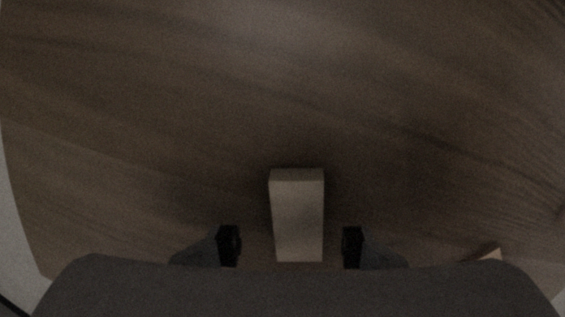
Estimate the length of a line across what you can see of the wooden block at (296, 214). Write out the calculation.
Real size ≈ 2.8 cm
Edge pixels: (271, 214), (322, 214)
Size in pixels = 322 − 271 = 51 px
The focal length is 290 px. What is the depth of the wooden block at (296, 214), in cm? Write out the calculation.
Distance = focal length × real size / size in pixels = 290 × 2.8 / 51 = 15.9 cm
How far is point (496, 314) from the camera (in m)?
0.075
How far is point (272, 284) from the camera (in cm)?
9.6
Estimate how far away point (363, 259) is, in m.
0.138
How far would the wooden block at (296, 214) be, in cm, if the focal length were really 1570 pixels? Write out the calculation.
Distance = focal length × real size / size in pixels = 1570 × 2.8 / 51 = 86.2 cm
